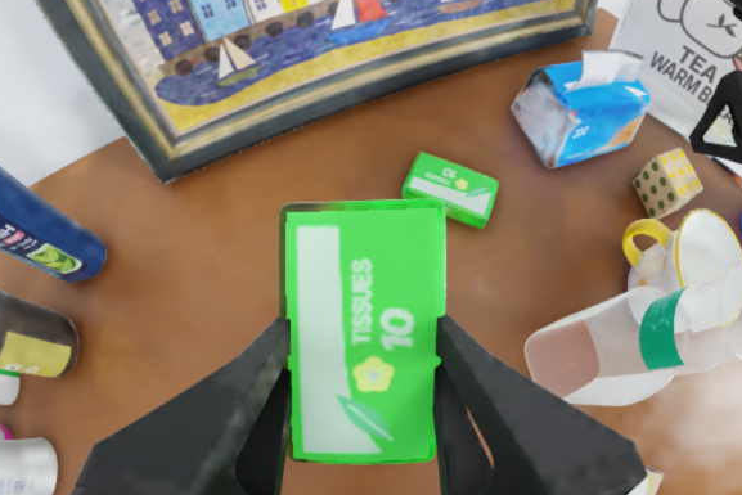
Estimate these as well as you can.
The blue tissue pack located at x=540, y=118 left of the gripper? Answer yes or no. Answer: no
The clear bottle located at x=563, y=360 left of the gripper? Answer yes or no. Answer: no
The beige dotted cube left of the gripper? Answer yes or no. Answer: no
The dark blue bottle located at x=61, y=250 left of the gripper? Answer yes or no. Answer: yes
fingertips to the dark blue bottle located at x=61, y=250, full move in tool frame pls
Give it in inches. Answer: Go 11 inches left, 3 inches down and 5 inches forward.
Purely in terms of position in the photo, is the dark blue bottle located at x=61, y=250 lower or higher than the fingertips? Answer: The dark blue bottle located at x=61, y=250 is higher in the photo.
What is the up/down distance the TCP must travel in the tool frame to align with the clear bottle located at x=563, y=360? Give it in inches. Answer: The clear bottle located at x=563, y=360 is 4 inches down.
